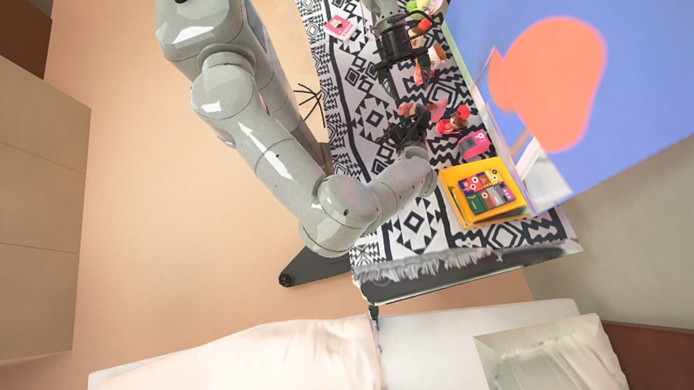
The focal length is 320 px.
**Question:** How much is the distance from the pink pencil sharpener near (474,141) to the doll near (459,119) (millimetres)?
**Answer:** around 82 mm

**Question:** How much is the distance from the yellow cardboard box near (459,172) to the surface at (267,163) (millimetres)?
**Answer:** around 632 mm

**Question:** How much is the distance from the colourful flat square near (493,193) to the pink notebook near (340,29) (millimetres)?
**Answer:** around 881 mm

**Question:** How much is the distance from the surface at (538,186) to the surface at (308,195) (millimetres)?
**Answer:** around 671 mm

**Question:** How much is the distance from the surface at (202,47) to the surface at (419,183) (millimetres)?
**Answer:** around 485 mm

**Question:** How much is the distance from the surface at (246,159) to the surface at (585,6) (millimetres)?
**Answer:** around 708 mm

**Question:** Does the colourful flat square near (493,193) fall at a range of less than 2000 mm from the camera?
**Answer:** yes

